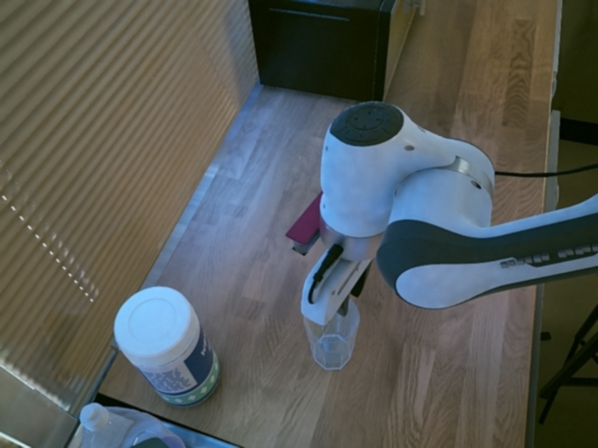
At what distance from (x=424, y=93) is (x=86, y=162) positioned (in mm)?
775

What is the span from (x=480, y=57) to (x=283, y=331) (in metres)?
0.841

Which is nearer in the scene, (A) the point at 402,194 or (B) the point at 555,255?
(B) the point at 555,255

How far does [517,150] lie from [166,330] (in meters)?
0.803

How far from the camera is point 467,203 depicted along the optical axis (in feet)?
1.563

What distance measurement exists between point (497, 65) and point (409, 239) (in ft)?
3.146

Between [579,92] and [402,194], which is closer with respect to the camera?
[402,194]

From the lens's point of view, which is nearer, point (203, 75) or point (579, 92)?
point (203, 75)

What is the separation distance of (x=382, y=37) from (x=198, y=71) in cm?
36.8

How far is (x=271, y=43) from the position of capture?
44.47 inches

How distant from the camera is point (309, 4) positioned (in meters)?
1.026

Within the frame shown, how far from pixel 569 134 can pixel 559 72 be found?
351 millimetres

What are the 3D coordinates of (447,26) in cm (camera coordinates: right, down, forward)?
(38.2, -50.8, 134.5)

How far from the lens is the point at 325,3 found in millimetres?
1017

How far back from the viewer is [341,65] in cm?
111.9

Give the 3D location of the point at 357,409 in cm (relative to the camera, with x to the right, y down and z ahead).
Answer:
(8.8, 28.3, 79.5)

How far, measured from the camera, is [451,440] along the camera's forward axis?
762 millimetres

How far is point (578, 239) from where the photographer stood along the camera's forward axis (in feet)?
1.318

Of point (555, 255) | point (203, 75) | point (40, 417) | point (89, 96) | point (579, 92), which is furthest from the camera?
point (579, 92)

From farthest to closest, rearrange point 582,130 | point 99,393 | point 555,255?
point 582,130 > point 99,393 > point 555,255

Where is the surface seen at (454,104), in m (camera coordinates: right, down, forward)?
(0.349, -0.269, 1.175)

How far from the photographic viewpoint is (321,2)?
3.345ft

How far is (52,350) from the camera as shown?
780 millimetres
